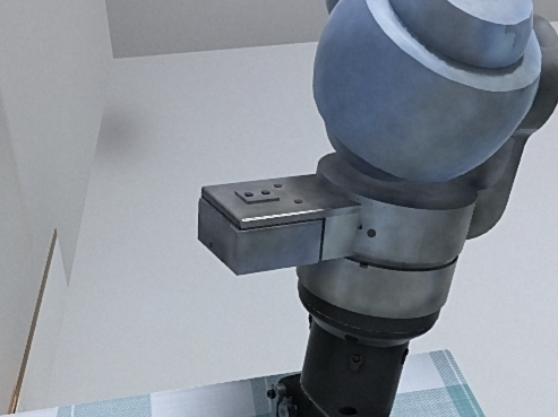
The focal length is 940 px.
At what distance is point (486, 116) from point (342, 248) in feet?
0.272

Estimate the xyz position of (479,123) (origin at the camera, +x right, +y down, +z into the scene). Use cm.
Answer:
(8.0, -3.4, 38.3)

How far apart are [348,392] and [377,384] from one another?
1.5 centimetres

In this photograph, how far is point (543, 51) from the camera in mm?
417

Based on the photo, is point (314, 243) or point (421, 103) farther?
point (314, 243)

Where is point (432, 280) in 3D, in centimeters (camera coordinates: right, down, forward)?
(6.9, 3.3, 42.1)

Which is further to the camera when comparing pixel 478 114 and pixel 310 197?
pixel 310 197

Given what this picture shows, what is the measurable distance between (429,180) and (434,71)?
57 millimetres

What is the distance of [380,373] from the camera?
17.59 inches

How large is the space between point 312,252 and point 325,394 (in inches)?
3.43

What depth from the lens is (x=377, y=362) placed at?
0.443 m

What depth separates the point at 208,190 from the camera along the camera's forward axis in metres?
0.408

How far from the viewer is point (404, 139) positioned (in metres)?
0.386

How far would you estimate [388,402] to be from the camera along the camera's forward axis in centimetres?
46.1

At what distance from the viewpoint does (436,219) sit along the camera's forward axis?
0.408 metres

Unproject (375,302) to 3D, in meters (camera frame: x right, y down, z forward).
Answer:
(0.043, 0.042, 0.417)

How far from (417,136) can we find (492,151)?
1.70 inches

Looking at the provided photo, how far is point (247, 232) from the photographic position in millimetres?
385

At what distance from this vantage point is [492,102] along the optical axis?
0.379 metres

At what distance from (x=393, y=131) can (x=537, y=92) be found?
7.6cm

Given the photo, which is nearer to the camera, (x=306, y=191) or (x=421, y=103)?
(x=421, y=103)
